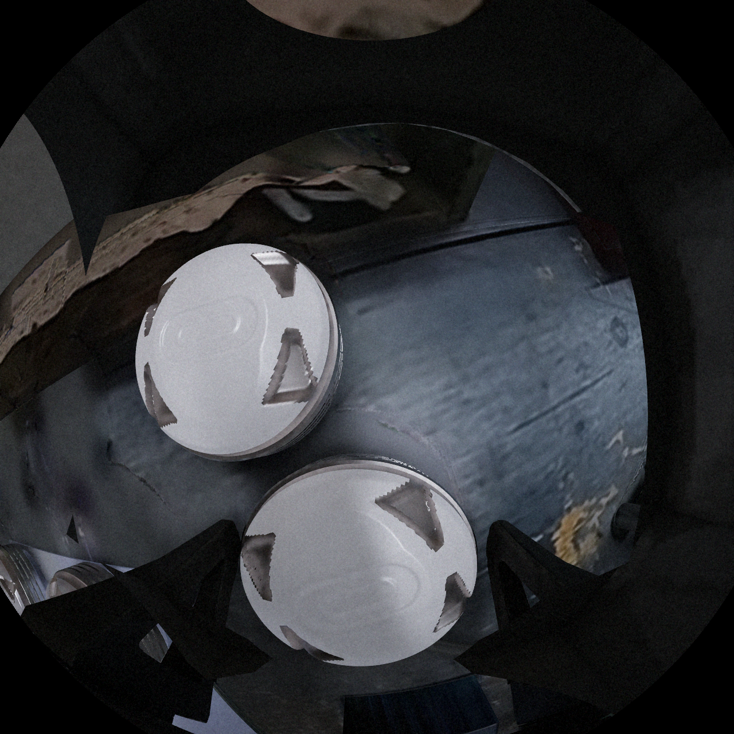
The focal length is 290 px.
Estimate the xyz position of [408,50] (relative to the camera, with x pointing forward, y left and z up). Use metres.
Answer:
(0.009, -0.002, 0.016)

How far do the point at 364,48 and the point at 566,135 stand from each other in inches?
0.55

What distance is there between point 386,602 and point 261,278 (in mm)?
105

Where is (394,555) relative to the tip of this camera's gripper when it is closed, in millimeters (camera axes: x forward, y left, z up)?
(-23, -9, 10)

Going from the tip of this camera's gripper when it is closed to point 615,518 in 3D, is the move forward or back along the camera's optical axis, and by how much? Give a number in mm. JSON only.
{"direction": "forward", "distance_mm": 18}

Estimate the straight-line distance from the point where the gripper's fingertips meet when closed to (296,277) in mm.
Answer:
93

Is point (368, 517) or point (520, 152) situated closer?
point (520, 152)

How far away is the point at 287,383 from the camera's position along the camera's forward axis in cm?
8.6

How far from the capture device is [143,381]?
3.23 inches

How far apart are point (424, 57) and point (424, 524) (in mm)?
93

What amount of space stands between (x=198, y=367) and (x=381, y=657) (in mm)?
110

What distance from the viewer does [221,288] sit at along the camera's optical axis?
0.278ft

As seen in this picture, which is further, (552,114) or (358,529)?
(358,529)

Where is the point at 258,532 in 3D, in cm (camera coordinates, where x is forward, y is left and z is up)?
(7.4, 3.2, -4.9)

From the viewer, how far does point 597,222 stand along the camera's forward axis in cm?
14.4

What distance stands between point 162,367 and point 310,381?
49 mm

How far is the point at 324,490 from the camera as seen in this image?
77 mm

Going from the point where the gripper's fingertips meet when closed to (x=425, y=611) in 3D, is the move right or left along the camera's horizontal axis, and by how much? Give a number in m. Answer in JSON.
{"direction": "right", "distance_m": 0.018}

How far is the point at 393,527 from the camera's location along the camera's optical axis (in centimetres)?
7.2

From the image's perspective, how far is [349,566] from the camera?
0.067 m

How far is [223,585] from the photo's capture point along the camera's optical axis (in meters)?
0.071

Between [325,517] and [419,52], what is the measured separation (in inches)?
3.44

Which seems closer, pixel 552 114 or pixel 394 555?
pixel 552 114

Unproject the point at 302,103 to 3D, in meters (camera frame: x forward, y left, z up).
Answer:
(0.012, 0.004, 0.015)

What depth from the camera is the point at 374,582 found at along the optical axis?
0.066m
